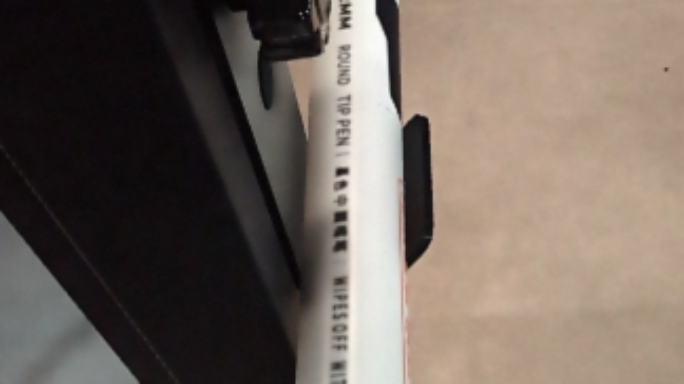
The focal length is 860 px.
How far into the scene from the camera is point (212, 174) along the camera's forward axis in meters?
0.088

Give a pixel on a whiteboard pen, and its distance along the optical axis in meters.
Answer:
(353, 214), 0.118 meters

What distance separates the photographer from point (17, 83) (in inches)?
3.05

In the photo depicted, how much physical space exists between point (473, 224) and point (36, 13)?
1.072 meters

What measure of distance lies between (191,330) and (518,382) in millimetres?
917

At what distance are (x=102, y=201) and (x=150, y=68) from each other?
0.87 inches

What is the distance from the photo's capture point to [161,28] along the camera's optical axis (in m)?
0.073

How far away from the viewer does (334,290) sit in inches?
4.41

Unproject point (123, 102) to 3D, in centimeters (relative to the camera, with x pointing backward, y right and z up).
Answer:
(-7.9, -1.9, 0.8)

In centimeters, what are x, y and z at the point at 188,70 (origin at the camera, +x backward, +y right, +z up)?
(-8.0, -1.4, 1.1)

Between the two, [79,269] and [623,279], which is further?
[623,279]

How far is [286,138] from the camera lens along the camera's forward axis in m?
0.119

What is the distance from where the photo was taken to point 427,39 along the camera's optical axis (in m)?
1.341

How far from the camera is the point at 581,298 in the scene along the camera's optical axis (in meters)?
1.035

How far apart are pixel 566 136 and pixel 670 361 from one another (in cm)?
36.3

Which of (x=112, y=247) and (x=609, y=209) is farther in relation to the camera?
(x=609, y=209)

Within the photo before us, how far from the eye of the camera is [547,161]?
1.169m

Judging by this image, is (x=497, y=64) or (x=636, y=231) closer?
(x=636, y=231)
